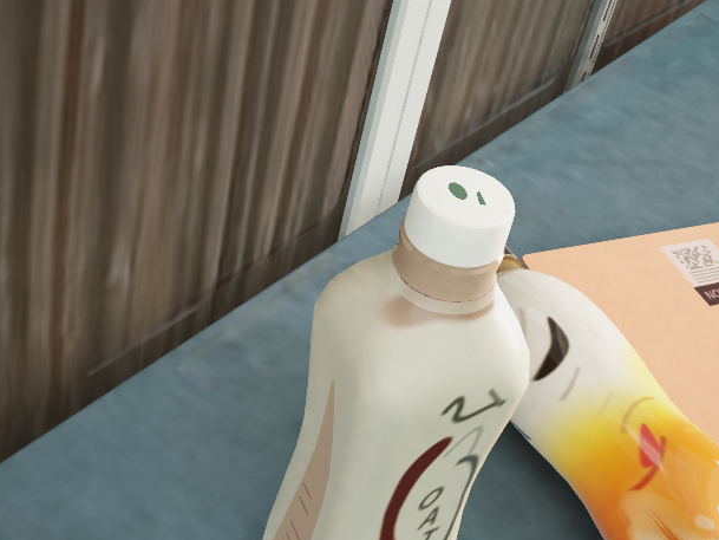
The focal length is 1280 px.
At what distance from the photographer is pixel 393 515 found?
1.430 ft

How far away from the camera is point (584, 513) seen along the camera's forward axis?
58.2 centimetres

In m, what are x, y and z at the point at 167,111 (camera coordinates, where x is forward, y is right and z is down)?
(0.590, -0.088, -0.073)

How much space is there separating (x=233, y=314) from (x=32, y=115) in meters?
0.162

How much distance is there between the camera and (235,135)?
0.649 metres

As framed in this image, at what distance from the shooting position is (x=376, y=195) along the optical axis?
0.807 meters

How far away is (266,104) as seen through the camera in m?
0.657

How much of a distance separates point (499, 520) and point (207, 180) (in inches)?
8.84

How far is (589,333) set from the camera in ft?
1.886

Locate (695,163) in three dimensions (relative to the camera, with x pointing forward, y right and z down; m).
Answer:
(0.822, 0.215, -0.068)

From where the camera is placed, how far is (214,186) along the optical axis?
65.9 centimetres

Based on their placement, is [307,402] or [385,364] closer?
[385,364]

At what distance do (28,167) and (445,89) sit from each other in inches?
14.10

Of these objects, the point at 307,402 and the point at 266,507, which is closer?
the point at 307,402

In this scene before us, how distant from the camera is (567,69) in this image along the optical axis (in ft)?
3.233

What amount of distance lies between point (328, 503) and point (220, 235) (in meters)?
0.277

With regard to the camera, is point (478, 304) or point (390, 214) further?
point (390, 214)
